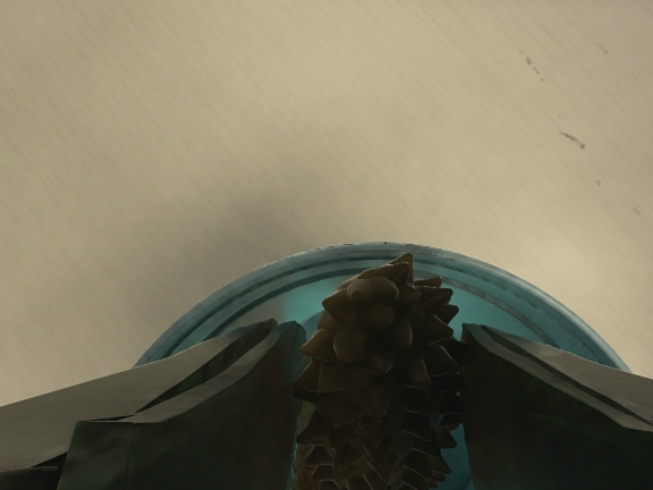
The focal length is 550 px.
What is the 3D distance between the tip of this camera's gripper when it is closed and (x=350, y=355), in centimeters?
1.8

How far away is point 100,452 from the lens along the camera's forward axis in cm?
2.8

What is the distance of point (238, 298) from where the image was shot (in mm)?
101

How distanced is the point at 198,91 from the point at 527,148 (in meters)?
0.16

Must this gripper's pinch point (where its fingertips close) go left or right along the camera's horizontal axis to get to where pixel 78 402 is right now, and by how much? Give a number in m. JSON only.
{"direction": "left", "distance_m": 0.028}

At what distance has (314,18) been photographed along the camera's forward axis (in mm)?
270

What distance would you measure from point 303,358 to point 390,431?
22mm

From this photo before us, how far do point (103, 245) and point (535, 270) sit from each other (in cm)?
20.0

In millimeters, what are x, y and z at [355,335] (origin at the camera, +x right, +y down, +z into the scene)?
(4, 13, 77)

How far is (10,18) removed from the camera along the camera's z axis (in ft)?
0.92

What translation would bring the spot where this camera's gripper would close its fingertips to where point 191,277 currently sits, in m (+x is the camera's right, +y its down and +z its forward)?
(-0.071, 0.008, 0.166)

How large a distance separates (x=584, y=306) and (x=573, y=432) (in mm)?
220

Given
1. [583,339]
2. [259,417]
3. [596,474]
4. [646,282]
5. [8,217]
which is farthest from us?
[8,217]

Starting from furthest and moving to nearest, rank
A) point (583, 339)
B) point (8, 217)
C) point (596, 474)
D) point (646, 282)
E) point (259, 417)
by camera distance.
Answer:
point (8, 217)
point (646, 282)
point (583, 339)
point (259, 417)
point (596, 474)

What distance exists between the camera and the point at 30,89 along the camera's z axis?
0.28 meters

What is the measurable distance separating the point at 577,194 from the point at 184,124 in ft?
0.62

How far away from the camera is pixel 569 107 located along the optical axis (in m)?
0.26

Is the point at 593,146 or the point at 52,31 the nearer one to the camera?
the point at 593,146

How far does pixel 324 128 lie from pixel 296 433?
0.14 meters

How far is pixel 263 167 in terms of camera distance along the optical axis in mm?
261

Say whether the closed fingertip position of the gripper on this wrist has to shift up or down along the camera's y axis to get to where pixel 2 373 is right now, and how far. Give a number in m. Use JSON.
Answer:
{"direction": "down", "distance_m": 0.051}

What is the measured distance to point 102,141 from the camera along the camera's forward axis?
0.27 metres

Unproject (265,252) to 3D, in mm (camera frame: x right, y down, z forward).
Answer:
(-28, 3, 255)

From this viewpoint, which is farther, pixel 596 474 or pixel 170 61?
pixel 170 61

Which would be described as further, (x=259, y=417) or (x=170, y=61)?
(x=170, y=61)

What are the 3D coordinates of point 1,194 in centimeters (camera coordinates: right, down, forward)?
(-15.2, -2.4, 26.8)

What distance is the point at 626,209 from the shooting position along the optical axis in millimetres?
246
